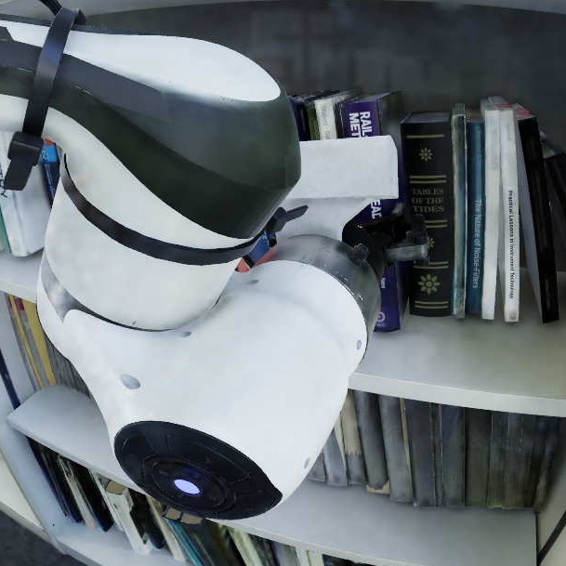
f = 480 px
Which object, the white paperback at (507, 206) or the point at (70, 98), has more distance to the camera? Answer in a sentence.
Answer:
The farther one is the white paperback at (507, 206).
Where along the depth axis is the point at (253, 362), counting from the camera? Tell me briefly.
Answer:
Roughly 19.2cm.
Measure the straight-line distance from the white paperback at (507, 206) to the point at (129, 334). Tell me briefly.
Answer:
40.9cm
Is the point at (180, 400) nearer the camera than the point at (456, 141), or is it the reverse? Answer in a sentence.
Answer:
The point at (180, 400) is nearer.
